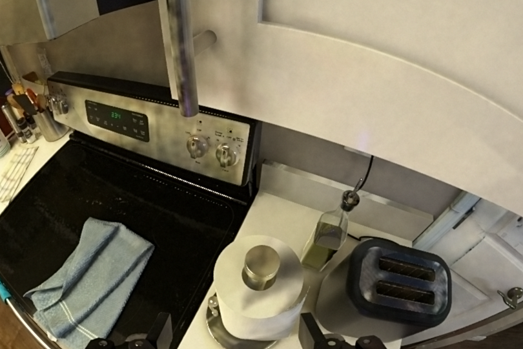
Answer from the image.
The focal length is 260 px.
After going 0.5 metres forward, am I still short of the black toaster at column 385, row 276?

No

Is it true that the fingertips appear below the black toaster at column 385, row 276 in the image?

Yes.

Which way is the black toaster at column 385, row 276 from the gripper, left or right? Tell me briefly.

Should be right.

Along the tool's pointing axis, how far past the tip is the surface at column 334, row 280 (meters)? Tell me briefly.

0.292 metres.

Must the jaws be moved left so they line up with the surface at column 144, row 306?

Yes

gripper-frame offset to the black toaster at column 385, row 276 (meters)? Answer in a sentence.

Move 0.258 metres to the right, 0.061 metres down and 0.204 metres forward.

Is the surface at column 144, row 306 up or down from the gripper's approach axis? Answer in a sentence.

For pointing at the surface at column 144, row 306, the required vertical shift in the gripper's own frame is down.

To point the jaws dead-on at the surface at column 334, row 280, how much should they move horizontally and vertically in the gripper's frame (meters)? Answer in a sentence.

The sideways and vertical offset from the gripper's axis to the surface at column 334, row 280 is 0.197 metres to the right and 0.089 metres down.

